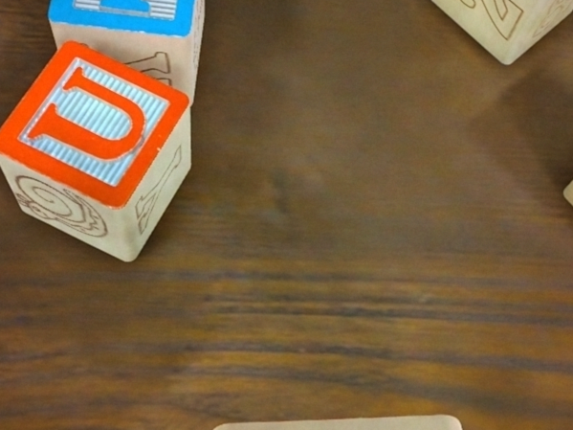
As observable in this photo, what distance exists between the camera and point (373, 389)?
0.589 ft

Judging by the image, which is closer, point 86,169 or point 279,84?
point 86,169

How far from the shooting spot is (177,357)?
178 mm

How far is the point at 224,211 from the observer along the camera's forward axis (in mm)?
193

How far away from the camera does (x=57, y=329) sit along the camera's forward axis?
179 mm

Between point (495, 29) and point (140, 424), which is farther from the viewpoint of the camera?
point (495, 29)

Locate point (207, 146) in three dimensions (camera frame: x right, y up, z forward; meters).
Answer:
(-0.019, 0.017, 0.200)

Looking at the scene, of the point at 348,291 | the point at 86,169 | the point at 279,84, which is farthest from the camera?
the point at 279,84

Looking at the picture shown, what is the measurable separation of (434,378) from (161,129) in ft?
0.27

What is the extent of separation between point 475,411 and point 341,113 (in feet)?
0.26

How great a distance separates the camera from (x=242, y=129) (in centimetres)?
20.2

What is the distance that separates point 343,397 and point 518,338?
4.4cm

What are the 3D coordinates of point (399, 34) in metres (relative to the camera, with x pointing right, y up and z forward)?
(0.030, 0.048, 0.218)

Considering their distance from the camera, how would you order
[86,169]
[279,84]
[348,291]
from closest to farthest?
[86,169], [348,291], [279,84]

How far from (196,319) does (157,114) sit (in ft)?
0.15

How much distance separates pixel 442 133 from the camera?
8.16 inches

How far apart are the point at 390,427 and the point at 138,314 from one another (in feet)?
0.32

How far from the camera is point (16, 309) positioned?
17.9cm

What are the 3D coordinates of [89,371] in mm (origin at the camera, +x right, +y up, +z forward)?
(-42, -34, 176)

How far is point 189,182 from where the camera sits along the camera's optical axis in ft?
0.64

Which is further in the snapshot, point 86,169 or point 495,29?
point 495,29

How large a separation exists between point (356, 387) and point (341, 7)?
102mm

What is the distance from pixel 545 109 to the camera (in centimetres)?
21.3
